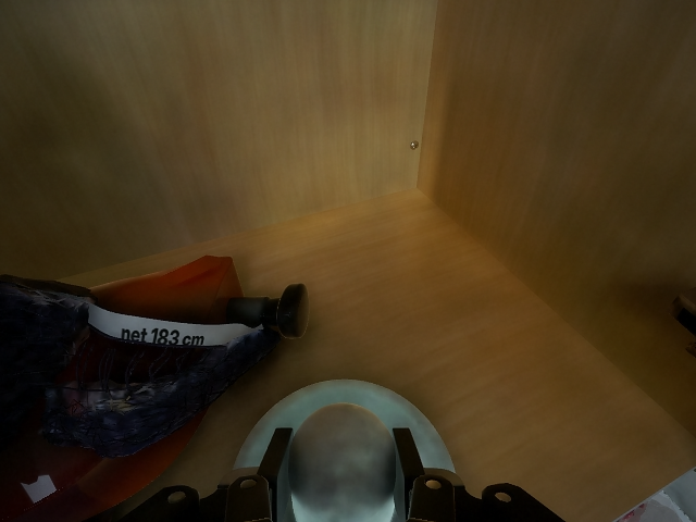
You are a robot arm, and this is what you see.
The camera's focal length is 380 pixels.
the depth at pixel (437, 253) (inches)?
12.6in
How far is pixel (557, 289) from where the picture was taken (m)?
0.263m
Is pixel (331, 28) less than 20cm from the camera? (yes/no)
no
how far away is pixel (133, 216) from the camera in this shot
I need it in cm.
30.0cm
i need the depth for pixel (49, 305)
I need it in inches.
6.4in
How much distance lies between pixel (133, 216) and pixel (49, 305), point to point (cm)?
15.5cm
